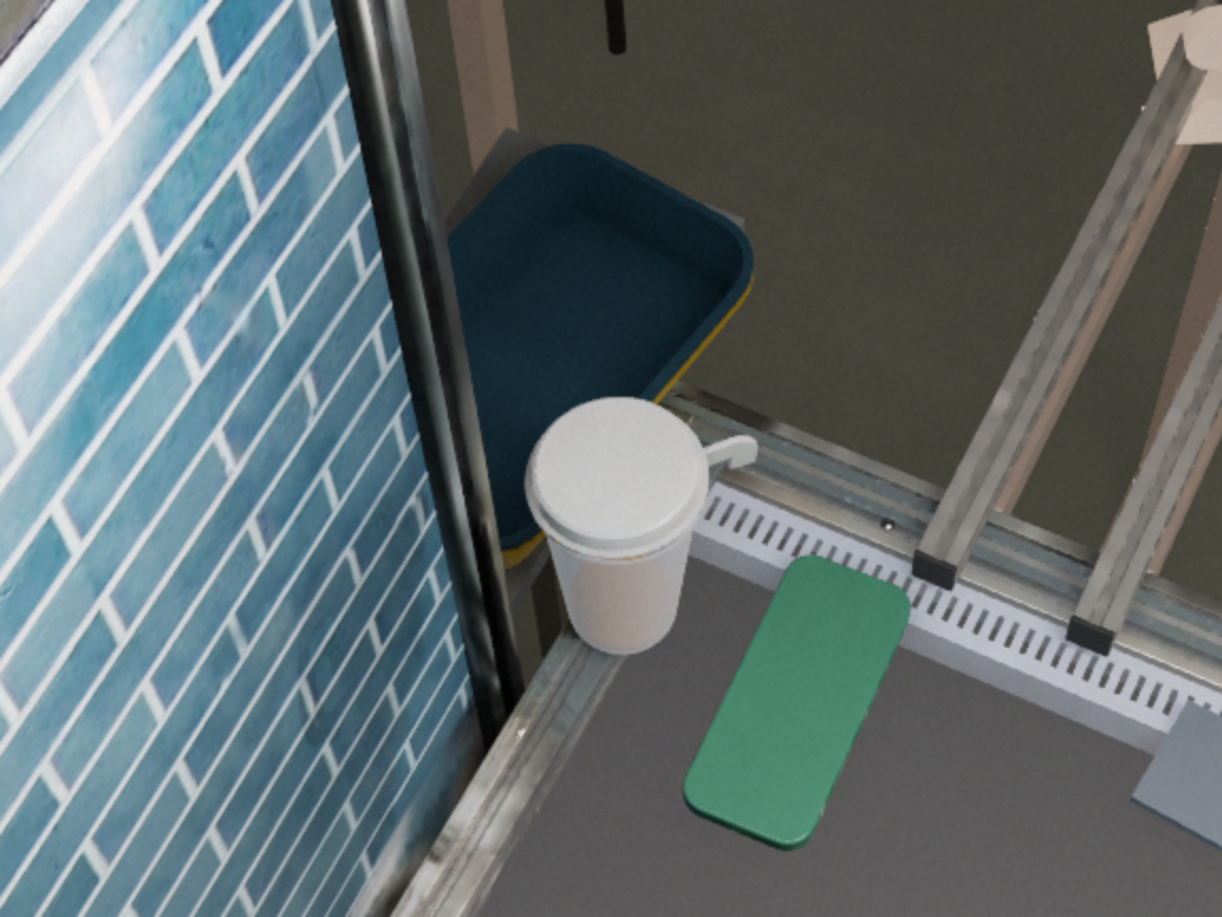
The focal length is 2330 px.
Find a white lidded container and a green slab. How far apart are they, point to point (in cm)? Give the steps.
White lidded container: pixel (635, 593), depth ≈ 144.8 cm
Green slab: pixel (819, 710), depth ≈ 150.1 cm
Gap in the image plane ≈ 14.3 cm
Depth gap = 150.1 - 144.8 = 5.3 cm
Distance = √(gap in the image plane² + depth gap²) = √(14.3² + 5.3²) = 15.3 cm
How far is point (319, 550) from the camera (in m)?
1.18
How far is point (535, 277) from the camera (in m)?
1.70
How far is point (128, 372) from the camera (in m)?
0.92
